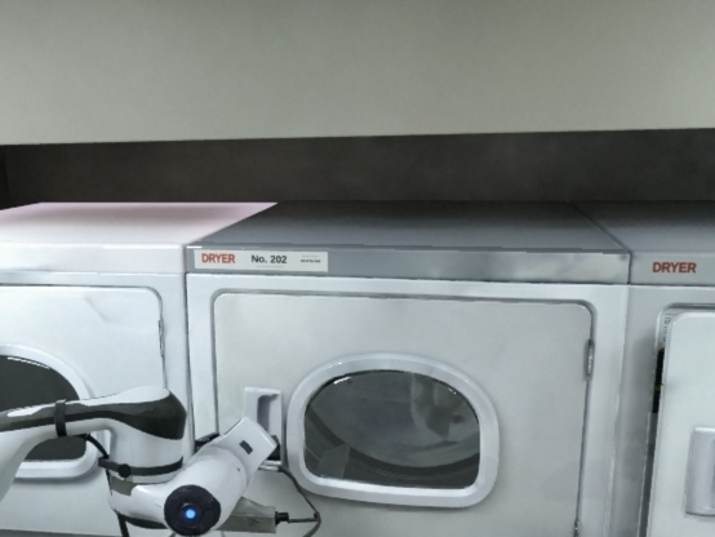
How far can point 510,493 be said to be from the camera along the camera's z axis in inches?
48.96

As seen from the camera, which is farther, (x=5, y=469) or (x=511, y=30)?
(x=511, y=30)

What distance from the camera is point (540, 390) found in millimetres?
1206

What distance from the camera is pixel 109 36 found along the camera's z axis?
118.2 cm

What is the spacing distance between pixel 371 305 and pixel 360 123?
0.281 metres

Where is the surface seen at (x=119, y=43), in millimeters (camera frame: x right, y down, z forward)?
(-373, -352, 1182)

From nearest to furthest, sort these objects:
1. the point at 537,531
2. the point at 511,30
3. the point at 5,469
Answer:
the point at 5,469, the point at 511,30, the point at 537,531

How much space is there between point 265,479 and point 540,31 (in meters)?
0.825

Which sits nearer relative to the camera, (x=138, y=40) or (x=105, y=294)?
(x=138, y=40)

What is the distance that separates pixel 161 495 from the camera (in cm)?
92.7

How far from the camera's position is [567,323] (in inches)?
46.54

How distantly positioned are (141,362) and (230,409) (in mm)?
174

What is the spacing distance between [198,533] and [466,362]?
0.502m

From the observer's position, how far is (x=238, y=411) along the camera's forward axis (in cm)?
128.0

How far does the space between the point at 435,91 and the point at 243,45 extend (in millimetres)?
296

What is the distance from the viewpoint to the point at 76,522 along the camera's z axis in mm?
1341

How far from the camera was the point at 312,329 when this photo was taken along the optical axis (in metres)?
1.236

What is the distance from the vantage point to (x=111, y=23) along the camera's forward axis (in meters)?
1.178

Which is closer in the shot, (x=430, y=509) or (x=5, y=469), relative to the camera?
(x=5, y=469)

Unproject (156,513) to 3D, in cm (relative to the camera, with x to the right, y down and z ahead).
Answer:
(-25.3, 30.9, 93.1)

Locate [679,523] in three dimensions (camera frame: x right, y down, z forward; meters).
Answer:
(0.473, 0.379, 1.167)

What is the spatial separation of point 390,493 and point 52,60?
894 millimetres

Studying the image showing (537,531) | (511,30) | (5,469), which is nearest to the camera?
(5,469)
